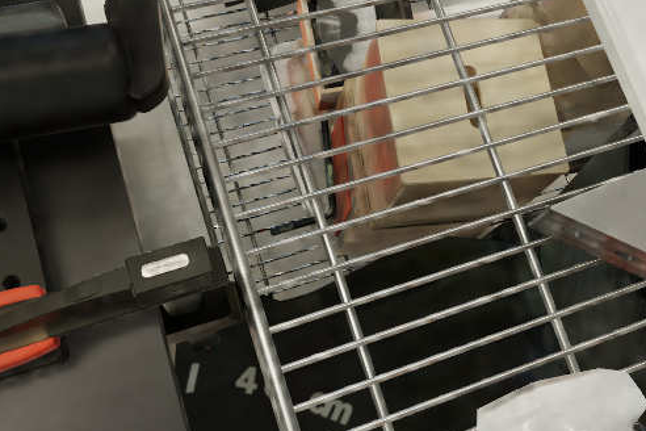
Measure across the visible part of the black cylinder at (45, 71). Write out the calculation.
Actual span ~ 5.4 cm
Edges: (34, 2), (56, 132)
Apparent span = sqrt((56 - 34)**2 + (132 - 2)**2) = 132 px
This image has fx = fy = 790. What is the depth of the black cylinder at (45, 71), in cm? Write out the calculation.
Distance = focal length * actual span / apparent span = 790 * 5.4 / 132 = 32.3 cm
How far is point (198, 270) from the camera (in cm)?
30.6
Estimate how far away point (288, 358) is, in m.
0.679
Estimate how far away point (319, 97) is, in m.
0.816
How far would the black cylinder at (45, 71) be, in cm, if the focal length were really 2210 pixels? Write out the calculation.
Distance = focal length * actual span / apparent span = 2210 * 5.4 / 132 = 90.4 cm
